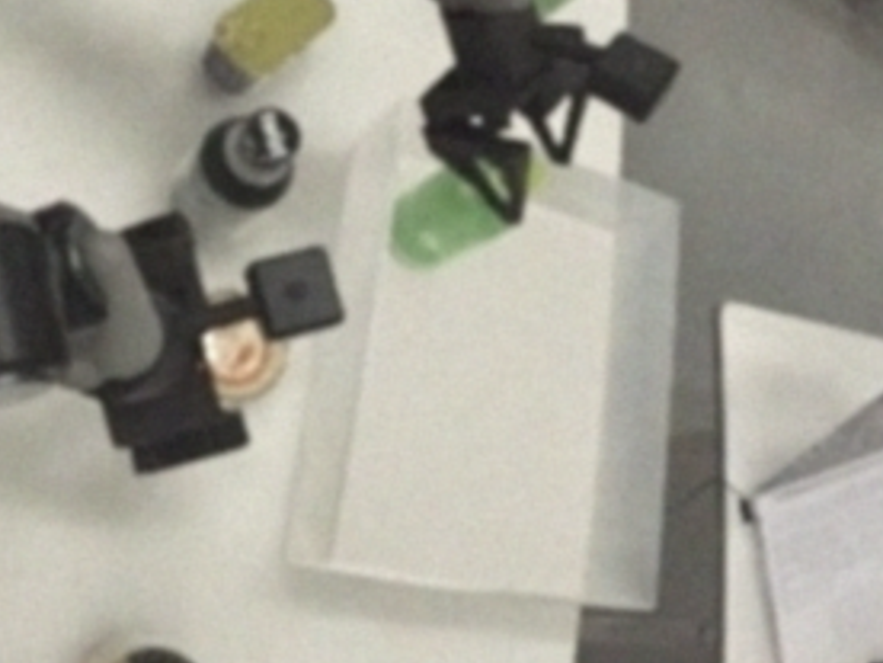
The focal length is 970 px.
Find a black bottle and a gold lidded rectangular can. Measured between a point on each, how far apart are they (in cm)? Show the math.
Black bottle: at (209, 193), depth: about 60.4 cm
Gold lidded rectangular can: at (238, 62), depth: about 67.6 cm
Offset in the image plane: about 9.6 cm
Depth offset = 67.6 - 60.4 = 7.2 cm
Total distance = sqrt(offset in the image plane^2 + depth offset^2) = sqrt(9.6^2 + 7.2^2) = 12.0 cm
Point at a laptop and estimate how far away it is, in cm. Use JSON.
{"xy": [878, 542], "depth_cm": 106.7}
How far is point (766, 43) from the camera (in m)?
2.376
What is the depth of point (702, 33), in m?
2.254
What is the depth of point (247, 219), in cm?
62.7
